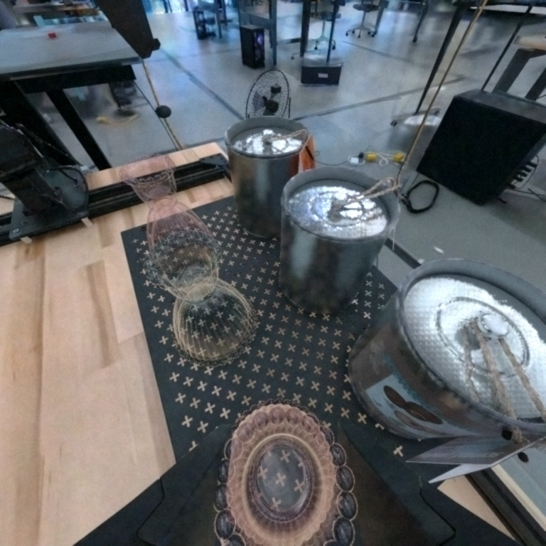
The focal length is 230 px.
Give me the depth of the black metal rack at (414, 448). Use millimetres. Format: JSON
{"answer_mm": 148}
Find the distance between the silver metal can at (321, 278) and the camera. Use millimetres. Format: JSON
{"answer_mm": 163}
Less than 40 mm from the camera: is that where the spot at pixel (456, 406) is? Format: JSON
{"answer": false}
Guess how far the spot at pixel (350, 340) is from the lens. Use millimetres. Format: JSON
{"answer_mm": 191}
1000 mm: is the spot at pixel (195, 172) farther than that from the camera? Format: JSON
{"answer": false}
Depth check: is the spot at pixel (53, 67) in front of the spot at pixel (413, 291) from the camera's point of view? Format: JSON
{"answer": false}
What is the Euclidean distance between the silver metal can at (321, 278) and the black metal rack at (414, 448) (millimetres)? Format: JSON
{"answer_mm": 122}
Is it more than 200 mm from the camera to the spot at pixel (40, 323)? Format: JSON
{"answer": true}
